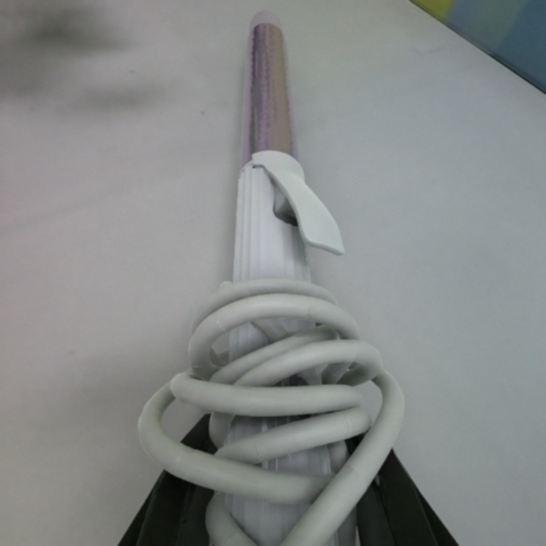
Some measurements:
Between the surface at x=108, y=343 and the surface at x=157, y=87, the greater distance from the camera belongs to the surface at x=157, y=87.
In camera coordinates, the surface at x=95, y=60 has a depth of 22.6 centimetres.
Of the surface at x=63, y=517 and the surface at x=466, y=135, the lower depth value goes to the surface at x=63, y=517.
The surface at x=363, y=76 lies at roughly 23.7 centimetres from the camera.
